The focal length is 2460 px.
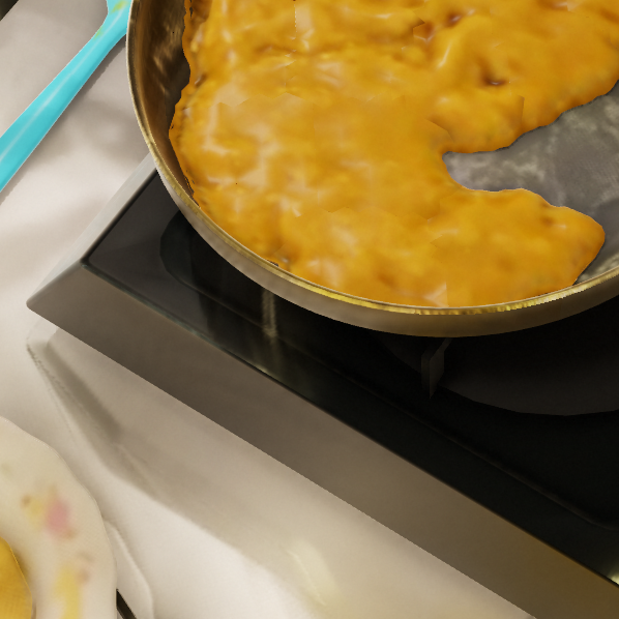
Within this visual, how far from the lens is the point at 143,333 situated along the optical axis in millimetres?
1091

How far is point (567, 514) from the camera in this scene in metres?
1.002

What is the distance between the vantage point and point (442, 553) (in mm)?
1080

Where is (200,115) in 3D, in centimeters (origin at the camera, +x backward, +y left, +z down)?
(-105.7, 4.7, -8.3)

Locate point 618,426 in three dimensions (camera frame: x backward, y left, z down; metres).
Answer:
(-1.028, -0.129, 0.049)

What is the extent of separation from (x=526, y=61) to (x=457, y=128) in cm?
4.4

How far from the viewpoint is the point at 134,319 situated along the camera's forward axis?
108.4cm

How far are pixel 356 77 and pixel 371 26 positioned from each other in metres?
0.028

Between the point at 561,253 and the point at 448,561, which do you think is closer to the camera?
the point at 561,253

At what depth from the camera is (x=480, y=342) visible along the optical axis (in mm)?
1044

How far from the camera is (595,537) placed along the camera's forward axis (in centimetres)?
99.7

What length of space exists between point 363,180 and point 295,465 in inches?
5.73

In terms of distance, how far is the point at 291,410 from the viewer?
1055 millimetres

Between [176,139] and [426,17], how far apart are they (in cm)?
12.4

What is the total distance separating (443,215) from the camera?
102.8 cm
